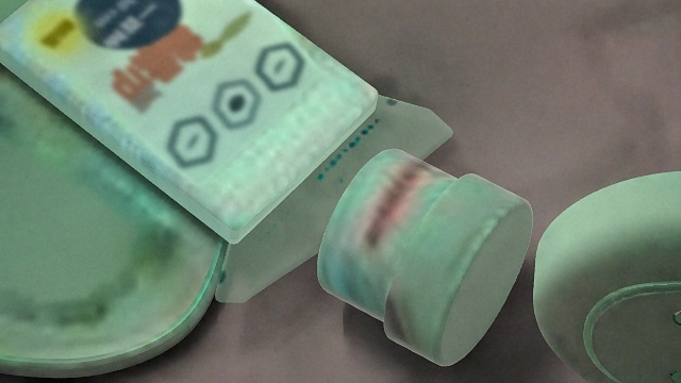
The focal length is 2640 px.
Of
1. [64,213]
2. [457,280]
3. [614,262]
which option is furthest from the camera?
[64,213]

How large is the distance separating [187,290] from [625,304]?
6.56 inches

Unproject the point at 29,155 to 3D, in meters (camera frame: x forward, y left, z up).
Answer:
(0.824, 0.097, 0.011)

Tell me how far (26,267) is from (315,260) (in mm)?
89

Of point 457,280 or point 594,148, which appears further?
point 594,148

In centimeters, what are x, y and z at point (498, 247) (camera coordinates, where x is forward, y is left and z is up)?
(77.5, -4.6, -1.6)

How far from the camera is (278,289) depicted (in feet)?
2.669

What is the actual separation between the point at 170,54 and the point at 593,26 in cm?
13.8

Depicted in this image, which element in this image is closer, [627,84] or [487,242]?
[487,242]

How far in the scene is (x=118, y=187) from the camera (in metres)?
0.819

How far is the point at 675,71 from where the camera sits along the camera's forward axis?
84.9 centimetres

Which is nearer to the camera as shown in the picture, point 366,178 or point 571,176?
point 366,178

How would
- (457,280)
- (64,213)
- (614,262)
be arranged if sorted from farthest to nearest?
(64,213) > (457,280) > (614,262)

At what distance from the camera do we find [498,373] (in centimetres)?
80.1

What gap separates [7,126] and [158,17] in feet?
0.192

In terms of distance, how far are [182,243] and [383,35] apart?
0.330 feet

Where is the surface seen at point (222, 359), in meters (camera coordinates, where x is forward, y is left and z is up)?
(0.804, 0.036, -0.051)

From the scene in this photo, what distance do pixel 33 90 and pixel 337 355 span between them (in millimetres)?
130

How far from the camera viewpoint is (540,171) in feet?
2.731

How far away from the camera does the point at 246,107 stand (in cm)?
82.2

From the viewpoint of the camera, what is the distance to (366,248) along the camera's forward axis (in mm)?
771

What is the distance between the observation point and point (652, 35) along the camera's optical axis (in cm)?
85.5

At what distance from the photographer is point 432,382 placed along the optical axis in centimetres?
80.0
